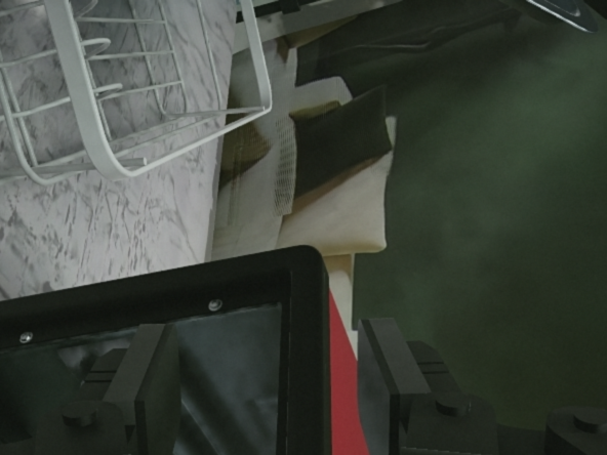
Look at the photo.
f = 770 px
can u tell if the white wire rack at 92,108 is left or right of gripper Left.
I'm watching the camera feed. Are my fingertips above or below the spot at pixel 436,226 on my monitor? Below.
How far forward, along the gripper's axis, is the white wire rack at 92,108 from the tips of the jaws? 21.8 cm.
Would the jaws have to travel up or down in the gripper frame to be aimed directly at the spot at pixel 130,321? Down.
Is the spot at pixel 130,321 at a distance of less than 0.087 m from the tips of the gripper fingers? Nope.
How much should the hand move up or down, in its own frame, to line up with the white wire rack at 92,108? 3.5 cm up.
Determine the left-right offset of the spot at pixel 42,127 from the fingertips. 14.6 cm to the left.
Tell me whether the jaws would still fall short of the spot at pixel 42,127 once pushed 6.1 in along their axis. Yep.
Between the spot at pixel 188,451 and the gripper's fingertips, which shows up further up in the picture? The gripper's fingertips.
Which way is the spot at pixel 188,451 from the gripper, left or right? Left.
